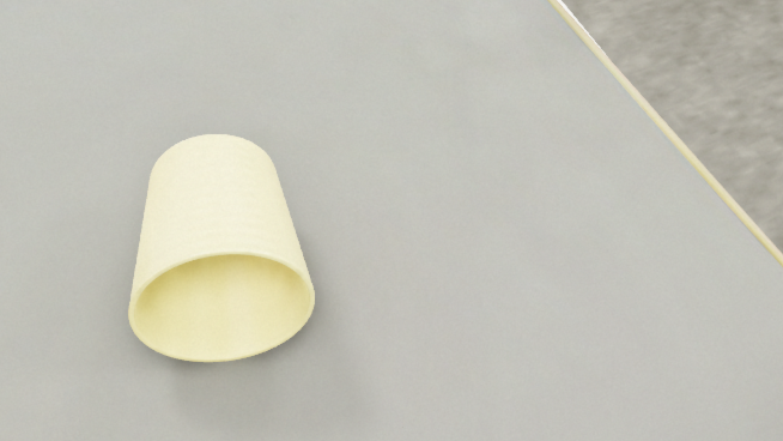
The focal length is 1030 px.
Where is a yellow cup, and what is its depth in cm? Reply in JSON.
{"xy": [243, 272], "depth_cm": 49.2}
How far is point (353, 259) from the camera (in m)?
0.514
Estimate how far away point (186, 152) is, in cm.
46.4
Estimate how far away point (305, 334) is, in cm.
48.3
